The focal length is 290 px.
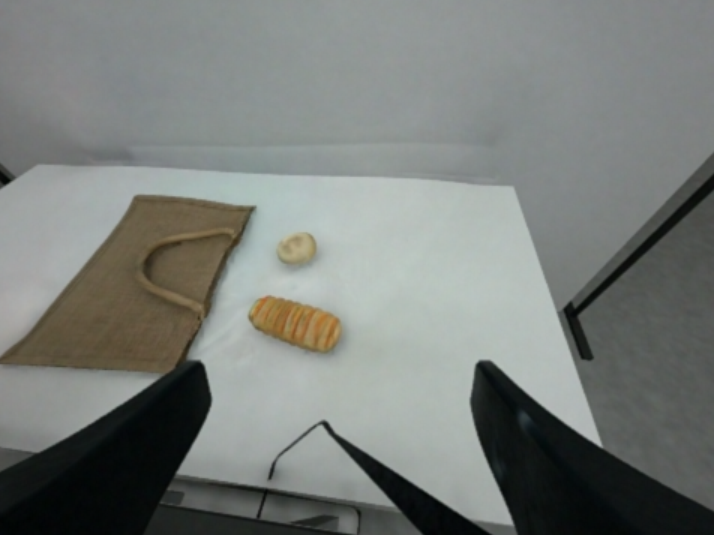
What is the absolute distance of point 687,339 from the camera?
3.836ft

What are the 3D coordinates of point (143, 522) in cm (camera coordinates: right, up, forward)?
(-5.9, -7.1, 7.9)

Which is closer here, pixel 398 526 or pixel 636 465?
pixel 398 526

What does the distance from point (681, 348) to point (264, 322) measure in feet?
5.49

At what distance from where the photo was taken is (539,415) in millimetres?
75

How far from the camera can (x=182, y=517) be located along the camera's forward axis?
10.12 inches

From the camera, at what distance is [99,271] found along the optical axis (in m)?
0.55

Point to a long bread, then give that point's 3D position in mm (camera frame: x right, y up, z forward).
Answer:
[275, 316], at (-123, -76, 436)

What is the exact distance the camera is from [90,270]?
55.8cm

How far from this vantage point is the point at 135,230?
62.2 centimetres

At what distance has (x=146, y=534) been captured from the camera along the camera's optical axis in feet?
0.82

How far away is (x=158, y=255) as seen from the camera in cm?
56.9

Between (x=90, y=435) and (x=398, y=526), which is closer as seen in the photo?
(x=90, y=435)

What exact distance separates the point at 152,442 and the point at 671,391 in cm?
163.4

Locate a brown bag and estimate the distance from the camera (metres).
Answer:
(147, 327), 0.461 metres

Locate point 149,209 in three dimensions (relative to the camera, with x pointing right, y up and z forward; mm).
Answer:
(-461, 128, 655)

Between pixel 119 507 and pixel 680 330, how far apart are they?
6.096ft

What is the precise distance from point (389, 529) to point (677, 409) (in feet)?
3.68

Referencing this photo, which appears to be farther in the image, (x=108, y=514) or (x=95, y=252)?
(x=95, y=252)
